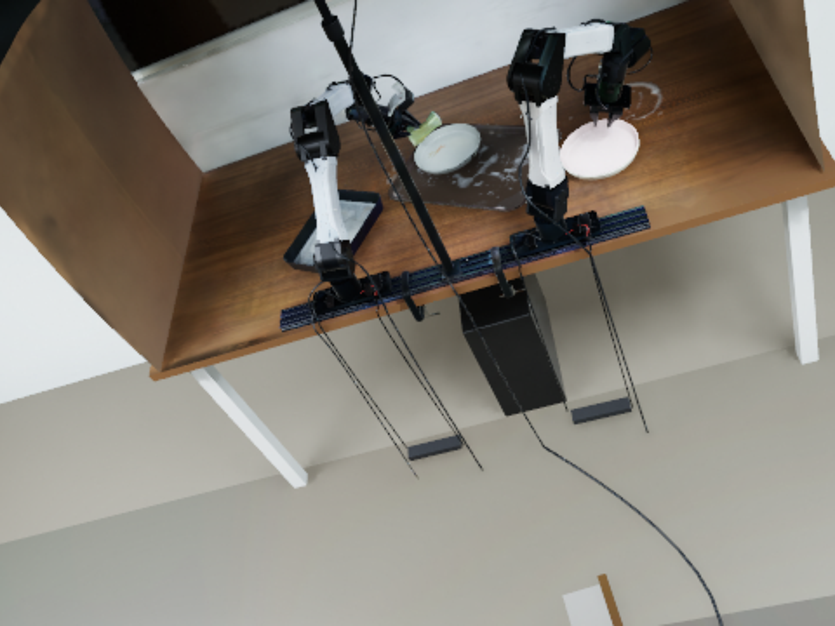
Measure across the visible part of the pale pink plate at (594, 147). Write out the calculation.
Actual size ≈ 17.8 cm
Edges: (561, 147), (636, 147)
Size in the image = 636 - 561 = 75 px
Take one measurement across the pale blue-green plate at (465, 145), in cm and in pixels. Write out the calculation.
Actual size ≈ 18.6 cm
Edges: (416, 165), (478, 133)
Size in the image = √((478 - 416)² + (165 - 133)²) = 70 px
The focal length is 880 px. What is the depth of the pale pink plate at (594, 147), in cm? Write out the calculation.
Distance = focal length × actual size / size in the image = 880 × 17.8 / 75 = 208.9 cm
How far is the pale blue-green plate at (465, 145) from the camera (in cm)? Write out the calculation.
Distance = focal length × actual size / size in the image = 880 × 18.6 / 70 = 233.8 cm
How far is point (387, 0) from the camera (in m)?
2.39
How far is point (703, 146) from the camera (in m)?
2.02
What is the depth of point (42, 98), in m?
2.09
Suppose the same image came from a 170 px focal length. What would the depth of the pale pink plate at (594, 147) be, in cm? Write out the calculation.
Distance = focal length × actual size / size in the image = 170 × 17.8 / 75 = 40.3 cm
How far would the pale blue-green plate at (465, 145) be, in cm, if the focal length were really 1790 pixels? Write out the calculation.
Distance = focal length × actual size / size in the image = 1790 × 18.6 / 70 = 475.6 cm
